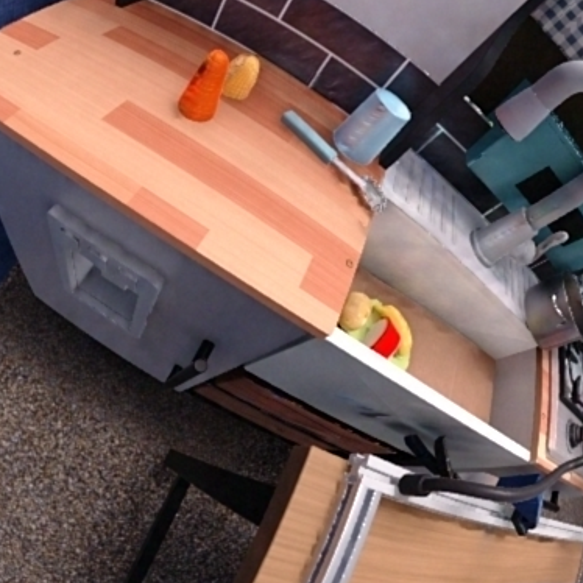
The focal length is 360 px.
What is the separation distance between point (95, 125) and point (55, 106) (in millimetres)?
38

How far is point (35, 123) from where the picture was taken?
178 millimetres

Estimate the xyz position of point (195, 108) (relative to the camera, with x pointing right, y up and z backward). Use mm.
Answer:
(-70, 135, -232)

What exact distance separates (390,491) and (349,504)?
3.1cm

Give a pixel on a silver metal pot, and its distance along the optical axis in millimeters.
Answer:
(561,320), 340 millimeters

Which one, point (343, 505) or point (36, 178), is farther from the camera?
point (36, 178)

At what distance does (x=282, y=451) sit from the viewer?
0.73 meters

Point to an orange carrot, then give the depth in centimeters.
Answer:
[198,100], 22.6 centimeters

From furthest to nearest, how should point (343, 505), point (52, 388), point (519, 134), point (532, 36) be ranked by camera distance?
point (52, 388)
point (532, 36)
point (519, 134)
point (343, 505)

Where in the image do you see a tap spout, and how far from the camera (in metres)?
(524, 119), 0.227 metres

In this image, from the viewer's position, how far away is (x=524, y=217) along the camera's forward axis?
1.050 feet

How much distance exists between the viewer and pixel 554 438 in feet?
1.08

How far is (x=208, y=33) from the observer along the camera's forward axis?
0.30m

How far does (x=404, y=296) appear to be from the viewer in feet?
1.40

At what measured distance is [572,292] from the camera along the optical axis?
1.271 ft

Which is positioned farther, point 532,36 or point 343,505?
point 532,36

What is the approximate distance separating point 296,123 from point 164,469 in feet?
2.08

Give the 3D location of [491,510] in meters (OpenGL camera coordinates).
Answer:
(0.182, -0.197, -0.243)

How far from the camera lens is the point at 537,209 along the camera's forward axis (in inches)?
12.18

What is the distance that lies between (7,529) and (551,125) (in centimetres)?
98.2
